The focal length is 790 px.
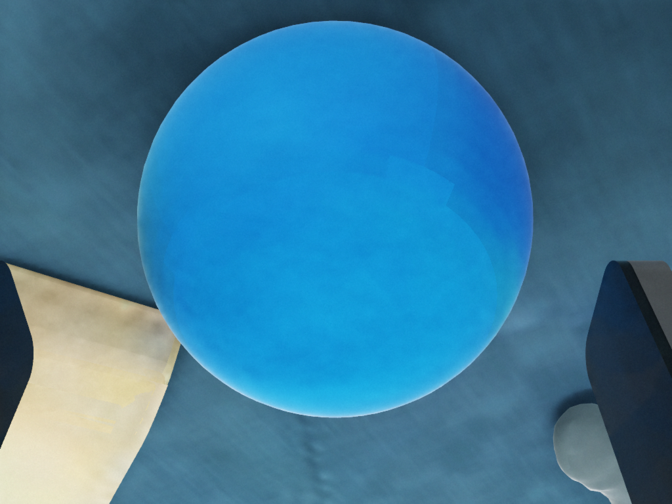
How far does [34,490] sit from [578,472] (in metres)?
0.131

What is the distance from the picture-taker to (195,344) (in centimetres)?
11.5

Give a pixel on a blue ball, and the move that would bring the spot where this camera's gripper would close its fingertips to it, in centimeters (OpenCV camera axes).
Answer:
(342,178), offset (0.5, -1.4, -2.2)

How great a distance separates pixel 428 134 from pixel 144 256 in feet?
0.152

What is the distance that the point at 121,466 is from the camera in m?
0.181

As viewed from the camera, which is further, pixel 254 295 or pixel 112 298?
pixel 112 298

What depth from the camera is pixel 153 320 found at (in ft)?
0.588

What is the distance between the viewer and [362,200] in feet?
0.327

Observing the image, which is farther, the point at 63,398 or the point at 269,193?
the point at 63,398

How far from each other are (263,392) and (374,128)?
0.042m

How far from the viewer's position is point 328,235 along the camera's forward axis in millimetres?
100

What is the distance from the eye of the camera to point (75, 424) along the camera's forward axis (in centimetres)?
17.2

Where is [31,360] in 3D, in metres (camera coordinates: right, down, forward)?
(-0.047, 0.017, 0.121)

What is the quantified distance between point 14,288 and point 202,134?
0.036 metres

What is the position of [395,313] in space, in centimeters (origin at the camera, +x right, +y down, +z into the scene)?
(0.8, 0.8, 10.4)

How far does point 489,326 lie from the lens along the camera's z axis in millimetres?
116

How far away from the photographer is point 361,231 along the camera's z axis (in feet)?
0.328
